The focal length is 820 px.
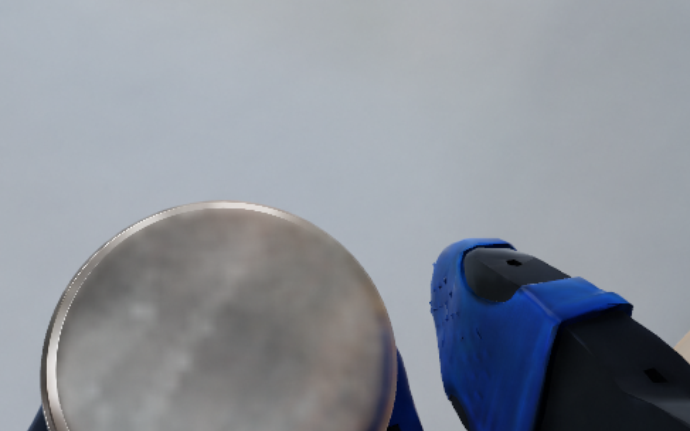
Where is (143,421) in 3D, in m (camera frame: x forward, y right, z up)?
(0.108, -0.026, -0.027)

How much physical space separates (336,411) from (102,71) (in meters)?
0.89

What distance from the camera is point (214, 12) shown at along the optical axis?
923 millimetres

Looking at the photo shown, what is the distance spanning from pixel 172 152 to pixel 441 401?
0.40 m

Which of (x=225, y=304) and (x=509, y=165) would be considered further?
(x=509, y=165)

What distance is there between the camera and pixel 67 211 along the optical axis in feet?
3.05

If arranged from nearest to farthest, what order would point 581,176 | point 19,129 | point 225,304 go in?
1. point 225,304
2. point 581,176
3. point 19,129

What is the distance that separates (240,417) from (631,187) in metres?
0.83

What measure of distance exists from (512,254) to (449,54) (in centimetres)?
81.9

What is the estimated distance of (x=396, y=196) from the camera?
89.5 centimetres

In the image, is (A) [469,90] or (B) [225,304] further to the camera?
(A) [469,90]

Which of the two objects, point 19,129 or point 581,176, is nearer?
point 581,176

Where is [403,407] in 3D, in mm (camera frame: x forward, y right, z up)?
(129, 9, -30)

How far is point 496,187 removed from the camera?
0.89 meters

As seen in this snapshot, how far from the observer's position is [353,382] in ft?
0.38

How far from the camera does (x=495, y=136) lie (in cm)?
88.7

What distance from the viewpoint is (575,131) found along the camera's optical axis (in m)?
0.88

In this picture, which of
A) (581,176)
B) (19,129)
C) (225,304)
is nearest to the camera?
(225,304)

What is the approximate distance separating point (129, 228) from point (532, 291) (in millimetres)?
61

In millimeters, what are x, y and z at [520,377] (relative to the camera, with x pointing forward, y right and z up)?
(96, 20, -19)

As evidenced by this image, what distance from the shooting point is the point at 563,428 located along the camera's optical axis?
0.299ft

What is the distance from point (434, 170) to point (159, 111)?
0.32 m

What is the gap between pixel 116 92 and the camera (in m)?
0.93
